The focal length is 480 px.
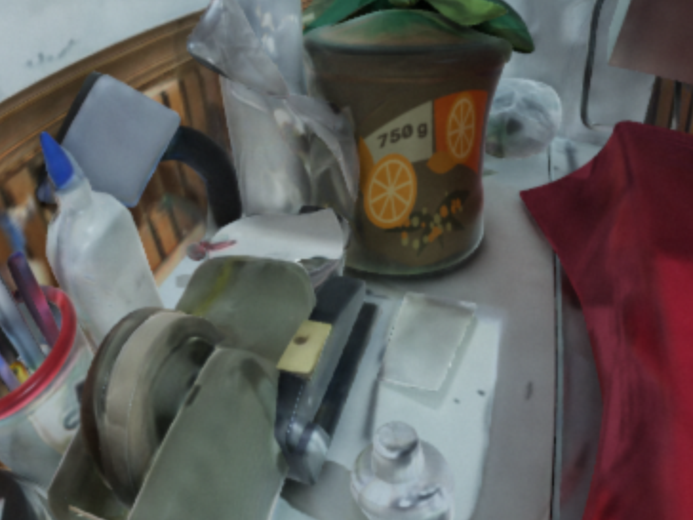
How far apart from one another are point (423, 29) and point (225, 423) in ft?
0.89

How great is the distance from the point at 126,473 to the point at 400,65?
0.26m

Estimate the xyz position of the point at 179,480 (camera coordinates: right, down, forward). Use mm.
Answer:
(-63, 78, 156)

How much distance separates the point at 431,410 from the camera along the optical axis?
271 millimetres

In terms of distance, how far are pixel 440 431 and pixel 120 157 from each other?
251 millimetres

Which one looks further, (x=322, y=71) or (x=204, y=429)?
(x=322, y=71)

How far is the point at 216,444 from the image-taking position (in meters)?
0.17

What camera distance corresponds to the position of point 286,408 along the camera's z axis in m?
0.22

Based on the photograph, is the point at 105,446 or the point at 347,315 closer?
the point at 105,446

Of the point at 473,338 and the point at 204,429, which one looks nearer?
the point at 204,429

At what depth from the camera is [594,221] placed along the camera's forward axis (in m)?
0.33

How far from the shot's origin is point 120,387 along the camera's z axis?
16.4 centimetres

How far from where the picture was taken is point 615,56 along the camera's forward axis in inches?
13.01

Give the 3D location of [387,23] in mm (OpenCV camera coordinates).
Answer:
(24, -166, 311)

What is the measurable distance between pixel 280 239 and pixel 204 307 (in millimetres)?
89

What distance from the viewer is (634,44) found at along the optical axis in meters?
0.30

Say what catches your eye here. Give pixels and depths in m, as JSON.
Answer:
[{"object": "green tape dispenser", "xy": [178, 482], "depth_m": 0.156}]

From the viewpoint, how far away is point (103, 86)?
0.789 ft
